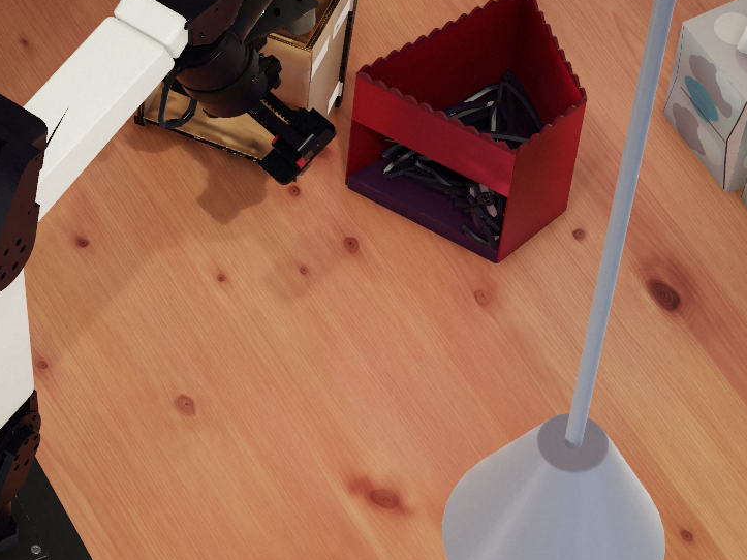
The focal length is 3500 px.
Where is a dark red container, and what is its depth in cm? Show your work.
Location: (434, 135)
Endpoints: (415, 40), (521, 245)
Size in pixels = √((521 - 415)² + (245 - 40)²) = 231 px
True size ≈ 19.9 cm
Distance = focal length × true size / size in pixels = 3500 × 19.9 / 231 = 301.5 cm
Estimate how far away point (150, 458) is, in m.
2.822
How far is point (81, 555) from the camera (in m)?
2.749
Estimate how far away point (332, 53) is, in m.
2.943
